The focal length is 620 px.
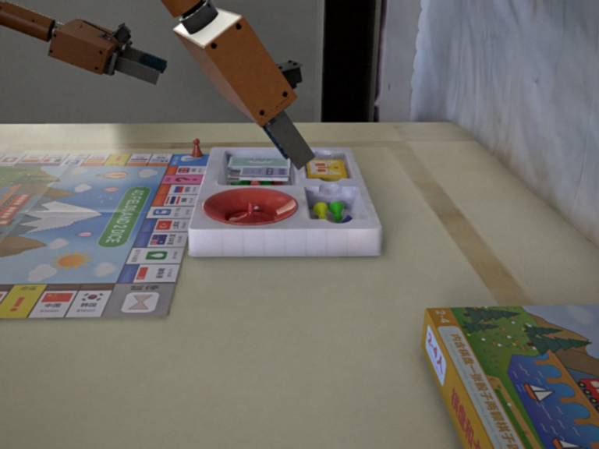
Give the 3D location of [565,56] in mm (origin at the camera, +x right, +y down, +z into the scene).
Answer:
(307, -194, 714)

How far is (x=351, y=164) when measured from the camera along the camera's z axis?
793mm

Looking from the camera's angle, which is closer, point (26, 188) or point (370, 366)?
point (370, 366)

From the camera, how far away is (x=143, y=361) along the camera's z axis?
0.461 m

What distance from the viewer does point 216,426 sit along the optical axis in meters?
0.400

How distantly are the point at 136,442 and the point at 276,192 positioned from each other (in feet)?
1.196

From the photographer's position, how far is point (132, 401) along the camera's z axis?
420 millimetres

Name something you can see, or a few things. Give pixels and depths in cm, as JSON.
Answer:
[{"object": "red round plastic dish", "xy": [228, 207], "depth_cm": 68.0}]

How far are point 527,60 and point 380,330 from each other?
0.493m

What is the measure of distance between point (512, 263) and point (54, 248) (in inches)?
18.12

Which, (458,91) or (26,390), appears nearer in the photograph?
(26,390)

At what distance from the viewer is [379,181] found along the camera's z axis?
82.5 centimetres

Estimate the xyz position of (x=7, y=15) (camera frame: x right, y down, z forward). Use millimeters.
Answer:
(-479, -344, 1016)

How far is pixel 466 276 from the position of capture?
1.931 feet

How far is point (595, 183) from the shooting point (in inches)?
26.08

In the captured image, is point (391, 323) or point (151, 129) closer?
point (391, 323)

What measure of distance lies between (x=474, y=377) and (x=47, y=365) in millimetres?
302

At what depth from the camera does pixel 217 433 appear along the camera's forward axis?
1.293 ft
